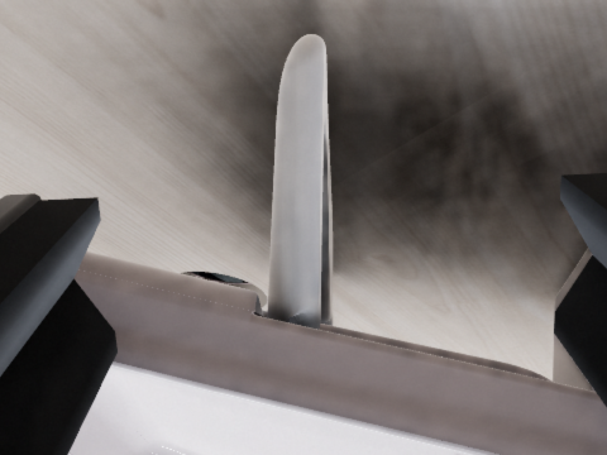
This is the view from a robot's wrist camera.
### camera to point x=51, y=424 distance pls
No need to be exact. Reply in plain English.
From the look of it, point x=51, y=424 is 8cm from the camera.

### Let me check the distance from point x=15, y=41 to point x=51, y=424. No need to be exact. Reply in plain English.
The segment joining point x=15, y=41 and point x=51, y=424 has a length of 18cm.

### Who's closer to the camera, point x=307, y=234 or point x=564, y=75? Reply in plain English.
Point x=307, y=234 and point x=564, y=75 differ in depth, and the closer of them is point x=307, y=234.

### What's the as-the-crow-flies distance from point x=564, y=75 to point x=307, y=234? No need to be exact. Reply in plain English.
The distance separating point x=564, y=75 and point x=307, y=234 is roughly 11cm.

### Calculate the distance from point x=541, y=351 to point x=487, y=422. No need to be exact. Reply in plain English.
Point x=541, y=351 and point x=487, y=422 are 30cm apart.

### depth from camera for point x=487, y=422
No need to be exact. Reply in plain English.
Point x=487, y=422 appears at a camera distance of 13cm.

### depth of point x=541, y=351
No need to be exact. Reply in plain English.
Along the camera's viewing axis, point x=541, y=351 is 42cm out.

